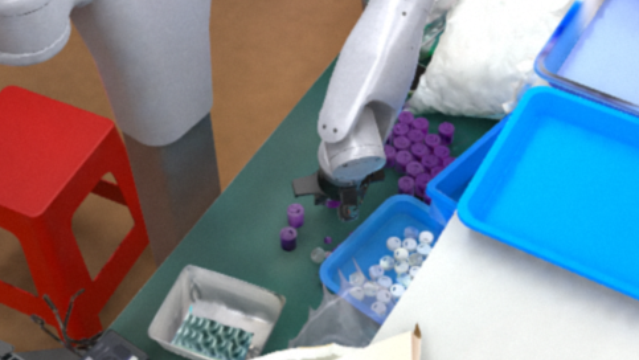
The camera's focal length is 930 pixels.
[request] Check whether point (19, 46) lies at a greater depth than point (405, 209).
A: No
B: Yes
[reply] A: No
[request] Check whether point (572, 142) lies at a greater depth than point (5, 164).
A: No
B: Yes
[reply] A: No
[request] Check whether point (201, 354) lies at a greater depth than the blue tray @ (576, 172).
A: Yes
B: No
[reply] A: Yes
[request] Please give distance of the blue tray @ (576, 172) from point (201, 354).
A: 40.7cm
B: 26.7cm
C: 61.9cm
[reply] C: 61.9cm
